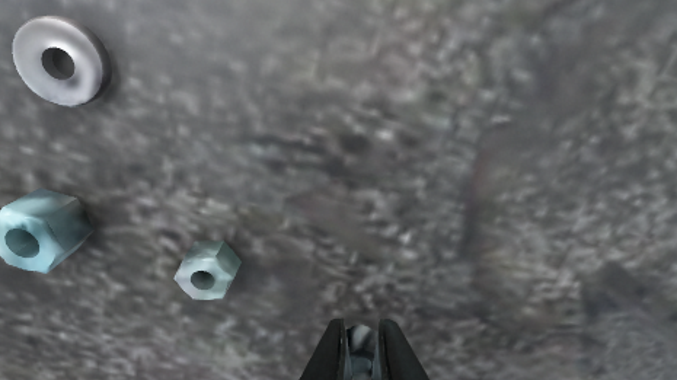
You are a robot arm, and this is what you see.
[INFO] the washer located at (29, 44) distance along gripper axis: 1cm.
[INFO] the hex nut located at (28, 243) relative offset (hand frame): 8cm to the left, 2cm up and 1cm forward.
[INFO] the washer located at (29, 44) side relative to gripper (left/right): Left.
